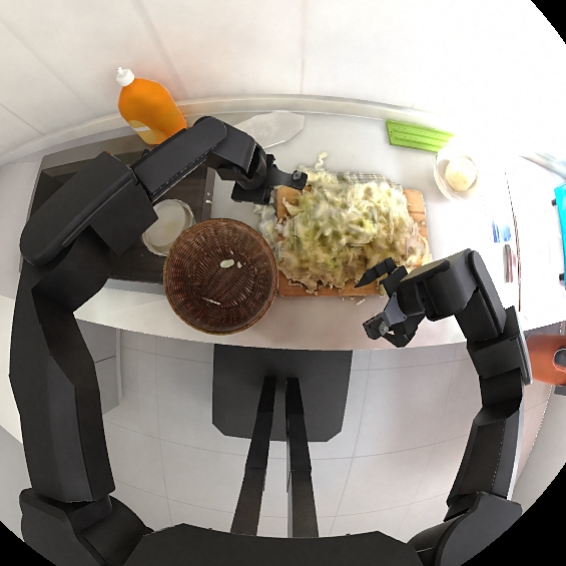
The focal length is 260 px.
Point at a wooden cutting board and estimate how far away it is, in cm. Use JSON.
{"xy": [284, 286], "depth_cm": 52.2}
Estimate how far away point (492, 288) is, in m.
0.279
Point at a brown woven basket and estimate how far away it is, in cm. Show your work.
Location: (190, 278)
Endpoints: (220, 218), (220, 335)
Apparent size = 335 - 218 = 117 px
Real size ~ 22.7 cm
Distance = focal length * real size / apparent size = 260 * 22.7 / 117 = 50.4 cm
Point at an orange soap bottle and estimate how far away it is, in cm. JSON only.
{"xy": [137, 110], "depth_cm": 46.8}
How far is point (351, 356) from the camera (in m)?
0.999
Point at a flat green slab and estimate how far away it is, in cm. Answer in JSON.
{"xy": [425, 137], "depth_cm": 54.5}
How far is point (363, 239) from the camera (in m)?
0.434
